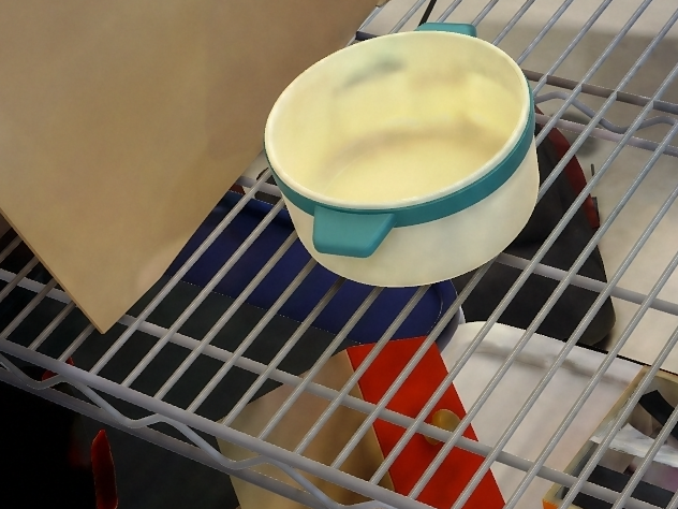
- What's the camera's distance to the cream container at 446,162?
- 899 mm
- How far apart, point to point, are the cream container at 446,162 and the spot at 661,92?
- 113 mm
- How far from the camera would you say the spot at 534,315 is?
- 1712 mm
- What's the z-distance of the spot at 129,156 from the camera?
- 886 mm
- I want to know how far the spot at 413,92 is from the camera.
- 907 mm
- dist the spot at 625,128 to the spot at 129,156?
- 251 mm
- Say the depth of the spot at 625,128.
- 926 mm
